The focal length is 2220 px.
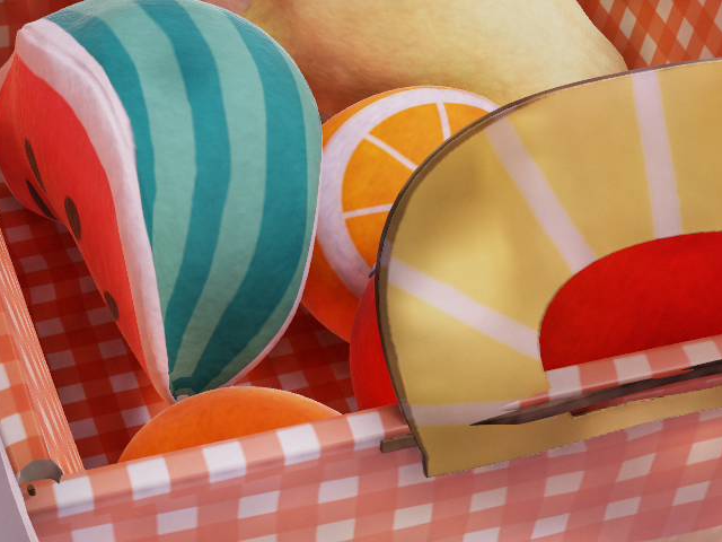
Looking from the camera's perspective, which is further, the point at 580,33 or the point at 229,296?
the point at 580,33

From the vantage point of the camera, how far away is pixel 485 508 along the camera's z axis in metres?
0.316

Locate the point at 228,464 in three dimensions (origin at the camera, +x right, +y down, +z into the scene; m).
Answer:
(-0.017, 0.025, 0.287)

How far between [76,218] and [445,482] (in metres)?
0.110

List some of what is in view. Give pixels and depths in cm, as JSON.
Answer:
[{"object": "watermelon slice toy", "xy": [115, 90], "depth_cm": 37.9}]

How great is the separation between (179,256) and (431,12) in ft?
0.353

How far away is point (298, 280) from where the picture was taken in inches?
14.56

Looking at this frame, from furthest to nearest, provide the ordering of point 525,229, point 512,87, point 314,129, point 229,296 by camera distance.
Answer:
point 512,87, point 314,129, point 229,296, point 525,229

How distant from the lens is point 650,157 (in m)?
0.295

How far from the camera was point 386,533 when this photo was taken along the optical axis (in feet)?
1.026

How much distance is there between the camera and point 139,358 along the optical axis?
0.375 metres

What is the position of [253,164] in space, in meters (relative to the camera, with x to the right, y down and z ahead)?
(-0.018, -0.018, 0.370)

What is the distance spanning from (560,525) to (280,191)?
8.0cm

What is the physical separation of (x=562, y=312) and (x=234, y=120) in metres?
0.067

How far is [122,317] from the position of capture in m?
0.379

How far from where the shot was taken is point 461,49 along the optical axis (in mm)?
446

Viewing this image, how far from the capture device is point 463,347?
29.2 cm

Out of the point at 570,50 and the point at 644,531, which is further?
the point at 570,50
